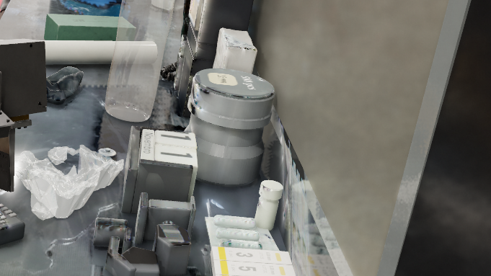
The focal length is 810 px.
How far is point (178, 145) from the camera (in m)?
1.074
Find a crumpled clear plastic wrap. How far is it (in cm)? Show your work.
Position in the image: (73, 193)
Edges: (24, 186), (115, 177)
Apparent size = sqrt((115 - 24)**2 + (186 - 177)**2) = 91 px
True size ~ 11.5 cm
Depth = focal length * true size / apparent size = 810 * 11.5 / 91 = 102.4 cm
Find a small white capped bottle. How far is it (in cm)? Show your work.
Position in the image: (274, 190)
Edges: (262, 229), (273, 180)
Apparent size = sqrt((273 - 262)**2 + (229 - 180)**2) = 50 px
True size ~ 6.3 cm
Depth = focal length * true size / apparent size = 810 * 6.3 / 50 = 102.1 cm
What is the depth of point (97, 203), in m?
1.024
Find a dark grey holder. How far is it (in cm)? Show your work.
Position in the image: (164, 256)
Edges: (93, 236), (190, 243)
Apparent size = sqrt((190 - 93)**2 + (243 - 236)**2) = 97 px
True size ~ 11.3 cm
Depth = focal length * true size / apparent size = 810 * 11.3 / 97 = 94.4 cm
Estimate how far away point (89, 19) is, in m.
1.602
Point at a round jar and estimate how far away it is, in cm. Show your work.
Position in the image: (241, 153)
Edges: (186, 127), (262, 142)
Apparent size = sqrt((262 - 186)**2 + (142 - 127)**2) = 77 px
True size ~ 11.1 cm
Depth = focal length * true size / apparent size = 810 * 11.1 / 77 = 116.8 cm
